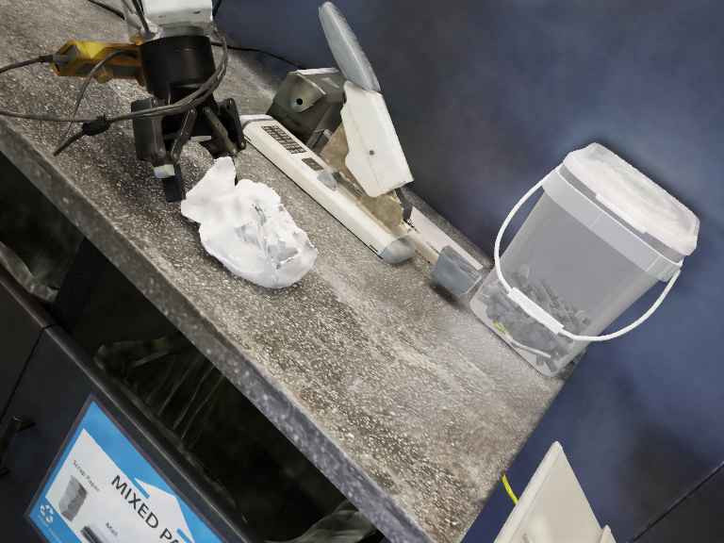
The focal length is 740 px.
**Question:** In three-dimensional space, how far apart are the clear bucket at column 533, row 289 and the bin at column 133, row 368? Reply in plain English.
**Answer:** Around 513 mm, point to point.

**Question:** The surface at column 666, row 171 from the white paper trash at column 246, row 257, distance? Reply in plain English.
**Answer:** That's roughly 647 mm.

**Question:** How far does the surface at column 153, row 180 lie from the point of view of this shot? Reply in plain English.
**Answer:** Estimated at 835 mm.

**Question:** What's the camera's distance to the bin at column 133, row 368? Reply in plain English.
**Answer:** Its depth is about 922 mm.

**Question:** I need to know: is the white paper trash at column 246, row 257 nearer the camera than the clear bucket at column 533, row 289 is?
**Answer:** yes

